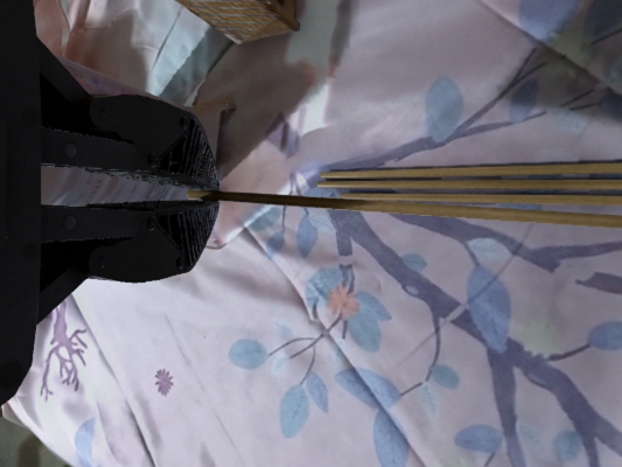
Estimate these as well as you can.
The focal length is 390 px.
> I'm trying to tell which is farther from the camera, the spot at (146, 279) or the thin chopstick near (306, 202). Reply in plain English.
As for the spot at (146, 279) and the thin chopstick near (306, 202), the farther away is the thin chopstick near (306, 202).
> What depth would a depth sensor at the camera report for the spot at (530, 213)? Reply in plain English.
Measured from the camera, the spot at (530, 213) is 16.8 centimetres away.
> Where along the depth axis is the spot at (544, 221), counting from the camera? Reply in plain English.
The spot at (544, 221) has a depth from the camera of 16.7 centimetres.
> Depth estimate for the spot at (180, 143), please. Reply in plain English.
The range from the camera to the spot at (180, 143) is 14.9 centimetres.
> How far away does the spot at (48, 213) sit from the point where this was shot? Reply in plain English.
The depth of the spot at (48, 213) is 9.3 centimetres.
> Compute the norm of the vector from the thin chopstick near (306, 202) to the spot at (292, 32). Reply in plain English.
From the thin chopstick near (306, 202) to the spot at (292, 32) it is 22.3 centimetres.
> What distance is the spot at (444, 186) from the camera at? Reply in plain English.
The scene depth at the spot at (444, 186) is 26.8 centimetres.
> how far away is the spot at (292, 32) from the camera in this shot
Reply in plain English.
From the lens, the spot at (292, 32) is about 34.1 centimetres away.
